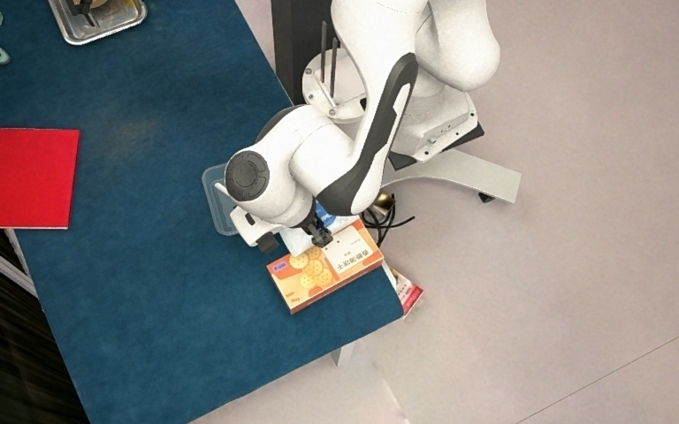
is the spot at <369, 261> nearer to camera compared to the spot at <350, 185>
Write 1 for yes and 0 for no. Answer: 0
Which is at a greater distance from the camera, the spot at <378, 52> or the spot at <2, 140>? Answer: The spot at <2, 140>.
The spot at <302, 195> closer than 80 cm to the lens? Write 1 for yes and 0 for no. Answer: 0
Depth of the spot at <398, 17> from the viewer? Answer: 89.7 cm.
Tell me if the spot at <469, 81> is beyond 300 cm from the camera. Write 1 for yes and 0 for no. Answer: 0
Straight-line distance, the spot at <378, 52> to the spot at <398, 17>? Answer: 4.8 cm.
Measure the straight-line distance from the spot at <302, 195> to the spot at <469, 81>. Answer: 32.3 cm.
